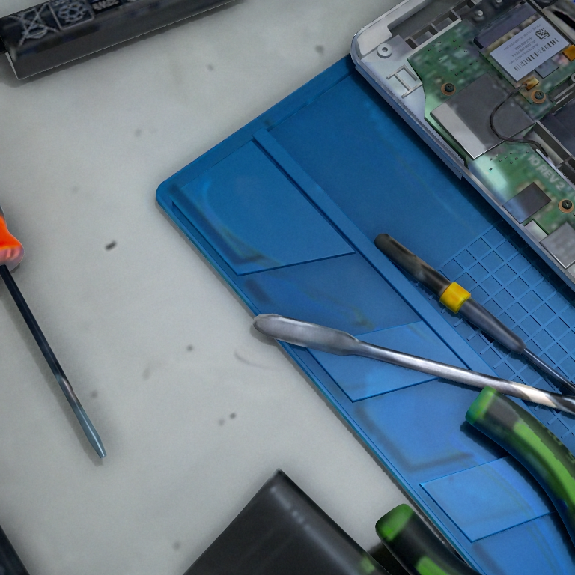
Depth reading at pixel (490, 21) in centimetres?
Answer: 45.7 cm
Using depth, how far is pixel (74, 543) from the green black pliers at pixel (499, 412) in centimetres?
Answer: 14.9 cm
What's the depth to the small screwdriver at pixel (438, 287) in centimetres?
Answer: 41.8 cm
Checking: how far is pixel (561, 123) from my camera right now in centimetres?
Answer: 44.4 cm
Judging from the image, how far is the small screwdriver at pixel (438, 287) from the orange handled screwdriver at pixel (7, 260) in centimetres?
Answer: 15.4 cm
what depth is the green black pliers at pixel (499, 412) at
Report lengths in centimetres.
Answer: 39.2 cm
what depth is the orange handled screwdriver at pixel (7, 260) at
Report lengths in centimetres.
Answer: 41.2 cm
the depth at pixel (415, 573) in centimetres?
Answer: 36.8 cm
